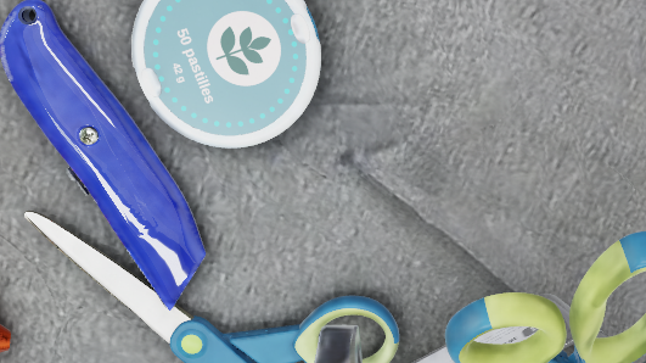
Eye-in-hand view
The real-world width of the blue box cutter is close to 3.8 cm.
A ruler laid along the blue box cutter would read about 13.1 cm.
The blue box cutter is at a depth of 37.8 cm.
